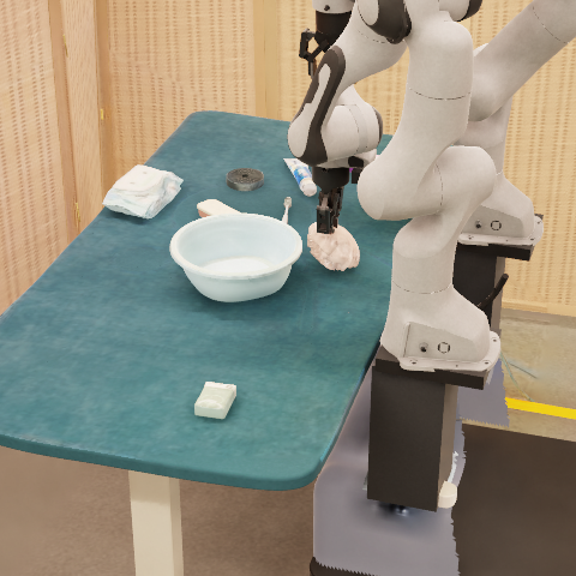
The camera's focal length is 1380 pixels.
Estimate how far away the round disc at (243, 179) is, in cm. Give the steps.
True size ≈ 8.3 cm
Opposite edges: (227, 179), (263, 179)
Size in the image = 263 - 227 = 36 px
Depth = focal length · true size / size in the image = 1380 · 8.3 / 36 = 318.2 cm
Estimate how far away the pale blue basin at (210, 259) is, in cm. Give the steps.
True size ≈ 24.4 cm
Opposite edges: (172, 258), (298, 258)
Size in the image = 298 - 172 = 126 px
Depth = focal length · true size / size in the image = 1380 · 24.4 / 126 = 267.2 cm
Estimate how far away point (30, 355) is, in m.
2.506
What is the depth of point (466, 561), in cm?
291.6
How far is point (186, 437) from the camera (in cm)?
232.1
